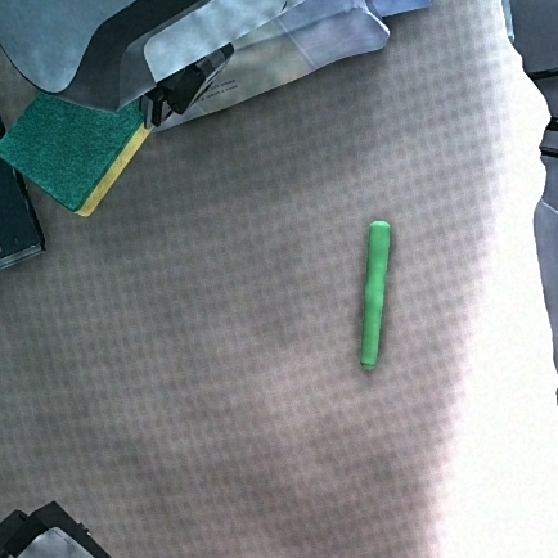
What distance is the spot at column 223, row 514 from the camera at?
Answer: 126cm.
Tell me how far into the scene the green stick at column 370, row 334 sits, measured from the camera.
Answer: 124cm.
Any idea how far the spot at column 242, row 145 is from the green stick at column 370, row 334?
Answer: 15cm.
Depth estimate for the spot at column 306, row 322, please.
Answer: 126cm.
